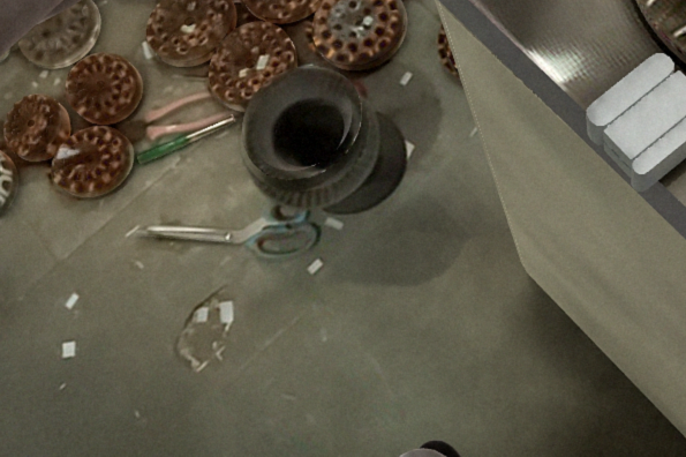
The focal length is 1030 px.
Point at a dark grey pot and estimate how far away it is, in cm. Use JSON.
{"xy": [277, 128], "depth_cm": 136.5}
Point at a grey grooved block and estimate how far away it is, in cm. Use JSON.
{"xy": [653, 125], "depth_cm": 40.4}
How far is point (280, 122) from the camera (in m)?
1.367
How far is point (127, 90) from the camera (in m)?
1.393
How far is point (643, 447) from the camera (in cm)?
117.2
